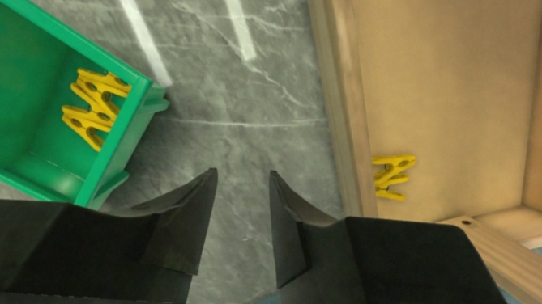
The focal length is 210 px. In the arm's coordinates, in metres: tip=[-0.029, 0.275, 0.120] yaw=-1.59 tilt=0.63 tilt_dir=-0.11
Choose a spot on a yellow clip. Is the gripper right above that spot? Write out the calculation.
Yellow clip: at (393, 160)
Where the gripper would land: (243, 137)
Offset right in the image ≈ 0.168 m
Offset up in the image ≈ -0.017 m
Image right, in the arm's axes = (cos(yaw), sin(yaw)) = (cos(-1.59), sin(-1.59)) = (-0.019, -1.000)
Image up, in the arm's axes = (-sin(yaw), cos(yaw)) = (1.000, -0.019)
Move = offset right * image right + offset up * image up = 0.168 * (-0.019, -1.000) + (-0.017) * (1.000, -0.019) = (-0.020, -0.168) m
Goal = tip + move = (-0.029, 0.275) + (-0.020, -0.168) = (-0.049, 0.107) m
Length of the move = sqrt((-0.020)^2 + (-0.168)^2) = 0.169 m
Lined up (within 0.02 m)? 0.169 >= 0.02, so no
